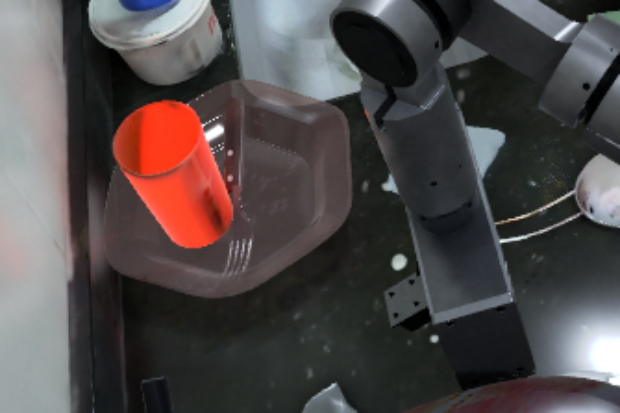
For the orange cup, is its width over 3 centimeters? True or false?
true
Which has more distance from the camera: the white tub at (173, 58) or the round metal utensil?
white tub
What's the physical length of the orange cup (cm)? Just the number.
13
